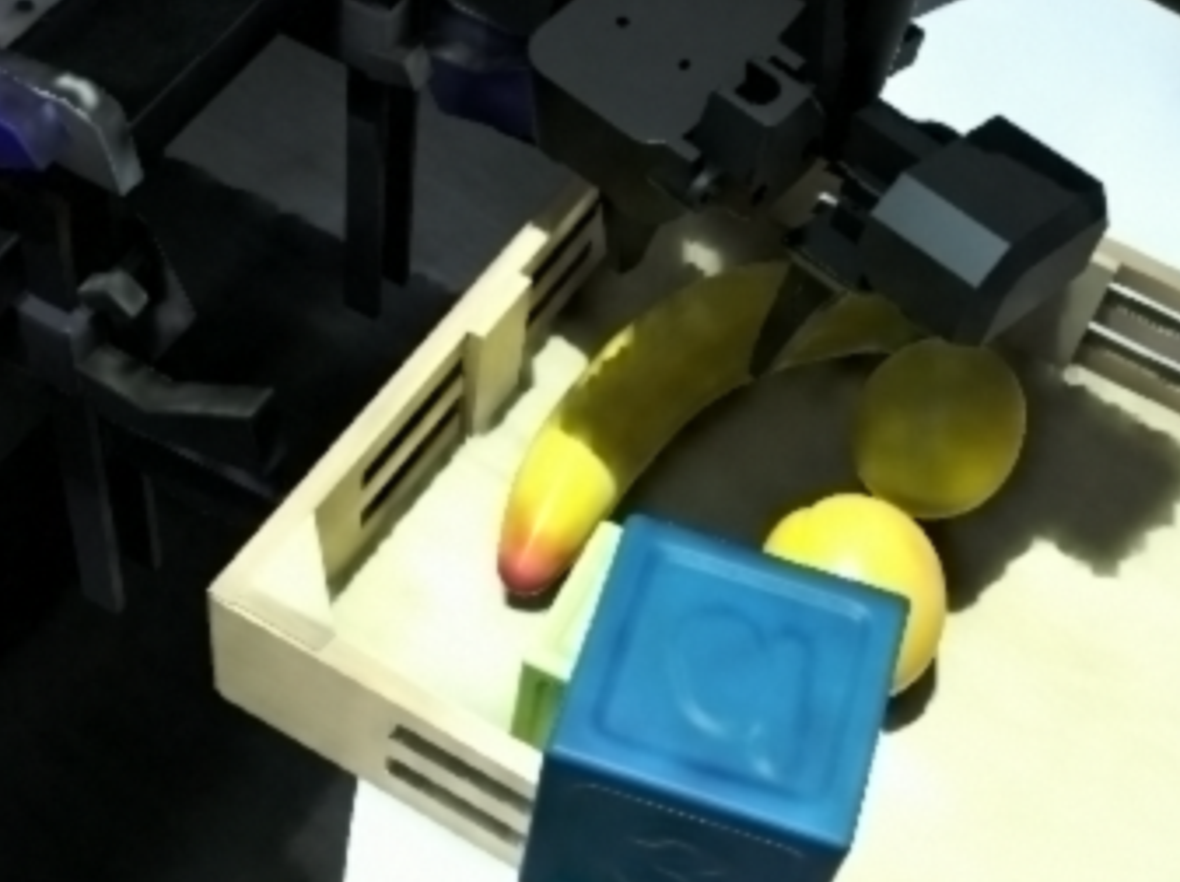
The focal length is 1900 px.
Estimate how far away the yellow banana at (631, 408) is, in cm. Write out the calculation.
Real size ≈ 3.4 cm
Endpoints: (588, 367), (665, 442)
Size in pixels = √((665 - 588)² + (442 - 367)²) = 107 px
Distance = focal length × real size / size in pixels = 1900 × 3.4 / 107 = 60.4 cm
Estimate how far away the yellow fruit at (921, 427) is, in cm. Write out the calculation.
Real size ≈ 5.3 cm
Endpoints: (850, 427), (1025, 427)
Size in pixels = 1025 - 850 = 175 px
Distance = focal length × real size / size in pixels = 1900 × 5.3 / 175 = 57.5 cm
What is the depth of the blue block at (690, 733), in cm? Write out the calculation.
Real size ≈ 5.2 cm
Endpoints: (564, 692), (864, 791)
Size in pixels = √((864 - 564)² + (791 - 692)²) = 316 px
Distance = focal length × real size / size in pixels = 1900 × 5.2 / 316 = 31.3 cm
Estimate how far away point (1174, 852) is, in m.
0.552
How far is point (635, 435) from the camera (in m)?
0.582
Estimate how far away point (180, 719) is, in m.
1.369
